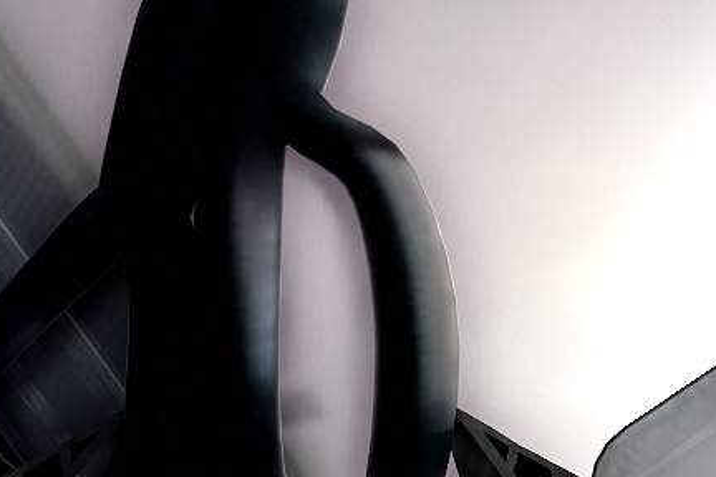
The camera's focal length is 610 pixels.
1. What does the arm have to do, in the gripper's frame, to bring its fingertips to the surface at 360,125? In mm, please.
Right 11 mm, up 51 mm and forward 8 mm
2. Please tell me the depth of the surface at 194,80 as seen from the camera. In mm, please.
95 mm
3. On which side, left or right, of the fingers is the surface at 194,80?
Left
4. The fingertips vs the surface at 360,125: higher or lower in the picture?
Lower
